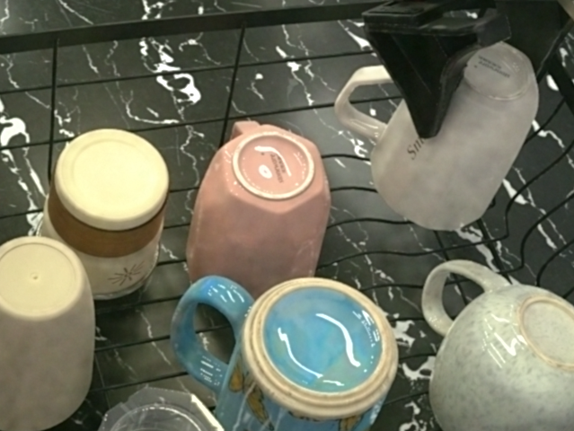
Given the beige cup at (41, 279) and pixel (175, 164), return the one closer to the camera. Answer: The beige cup at (41, 279)
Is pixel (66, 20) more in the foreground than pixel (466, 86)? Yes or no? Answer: No
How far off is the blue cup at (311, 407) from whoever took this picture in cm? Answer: 64.2 centimeters
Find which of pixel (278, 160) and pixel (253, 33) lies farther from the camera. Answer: Pixel (253, 33)
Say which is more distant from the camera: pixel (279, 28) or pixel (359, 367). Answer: Pixel (279, 28)
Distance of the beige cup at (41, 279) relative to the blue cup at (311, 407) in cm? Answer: 15.5 centimeters
